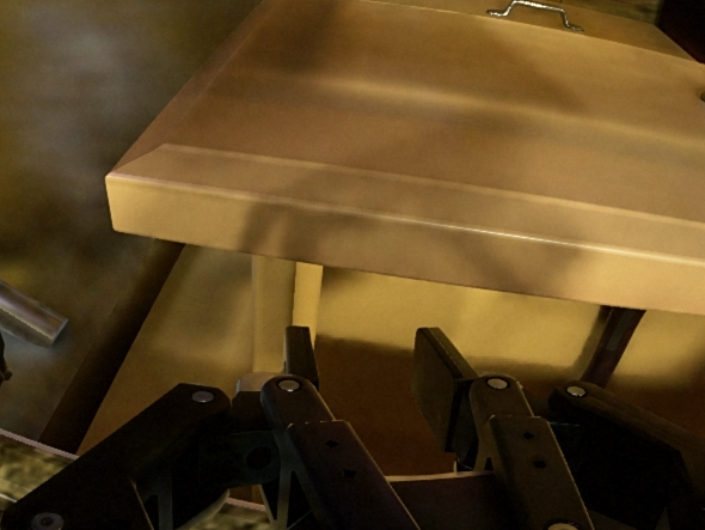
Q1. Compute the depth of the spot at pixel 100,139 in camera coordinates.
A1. about 40.3 centimeters

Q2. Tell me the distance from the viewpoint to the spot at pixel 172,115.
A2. about 12.8 centimeters

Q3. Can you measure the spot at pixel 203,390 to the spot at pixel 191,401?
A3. about 0.5 centimeters

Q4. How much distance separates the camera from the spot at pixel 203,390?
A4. about 11.5 centimeters

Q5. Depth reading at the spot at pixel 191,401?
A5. about 11.0 centimeters

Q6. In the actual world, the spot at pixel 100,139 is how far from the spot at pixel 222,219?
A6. about 34.5 centimeters

